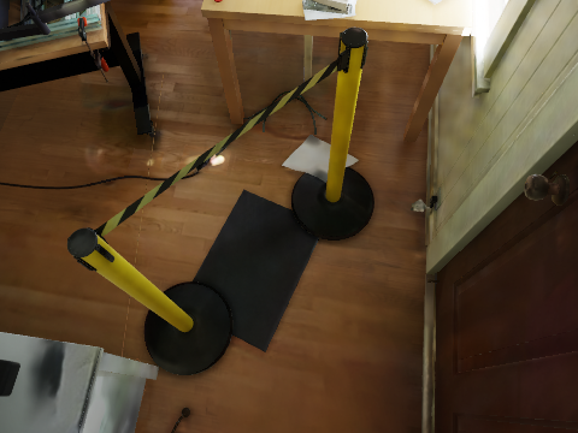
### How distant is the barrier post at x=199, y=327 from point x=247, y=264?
roughly 1.1 feet

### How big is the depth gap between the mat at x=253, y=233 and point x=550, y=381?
roughly 3.5 feet

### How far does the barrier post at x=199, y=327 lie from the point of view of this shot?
roughly 6.0 feet

